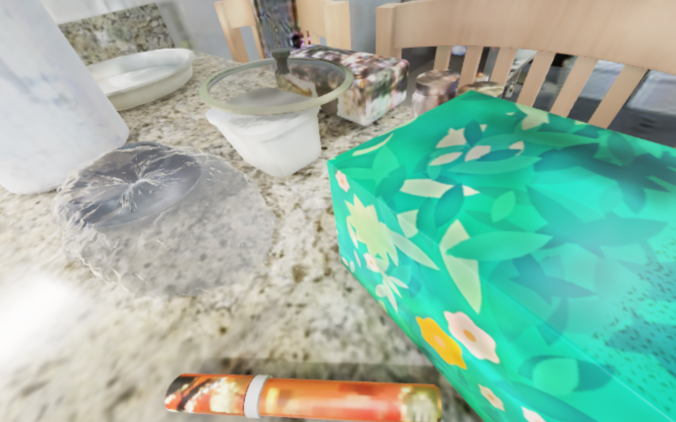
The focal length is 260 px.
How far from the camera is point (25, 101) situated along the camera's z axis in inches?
10.33

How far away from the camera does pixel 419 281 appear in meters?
0.113

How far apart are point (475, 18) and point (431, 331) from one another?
467 mm

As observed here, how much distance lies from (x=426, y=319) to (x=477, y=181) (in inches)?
2.66

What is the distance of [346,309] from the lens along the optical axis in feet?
0.569

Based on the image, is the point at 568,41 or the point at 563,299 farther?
the point at 568,41

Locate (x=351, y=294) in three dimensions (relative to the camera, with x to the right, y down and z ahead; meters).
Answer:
(0.009, 0.059, 0.181)

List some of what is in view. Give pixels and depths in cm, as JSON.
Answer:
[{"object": "white dish", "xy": [172, 71], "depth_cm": 48.4}, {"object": "orange pen", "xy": [265, 390], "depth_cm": 12.8}, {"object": "glass pot lid", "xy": [269, 89], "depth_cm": 25.1}, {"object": "wooden chair", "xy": [605, 23], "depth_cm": 32.3}]

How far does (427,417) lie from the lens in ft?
0.386

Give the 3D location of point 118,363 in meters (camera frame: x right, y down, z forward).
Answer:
(-0.141, 0.098, 0.160)

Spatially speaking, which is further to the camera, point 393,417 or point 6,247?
point 6,247

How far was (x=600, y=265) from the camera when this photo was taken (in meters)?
0.081

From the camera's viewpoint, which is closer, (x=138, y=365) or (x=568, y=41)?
(x=138, y=365)

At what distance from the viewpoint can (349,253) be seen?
171 millimetres

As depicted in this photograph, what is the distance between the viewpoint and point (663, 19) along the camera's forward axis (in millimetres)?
291

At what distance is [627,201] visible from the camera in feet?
0.320

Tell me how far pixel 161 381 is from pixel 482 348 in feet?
0.580

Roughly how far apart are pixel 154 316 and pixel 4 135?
10.59 inches
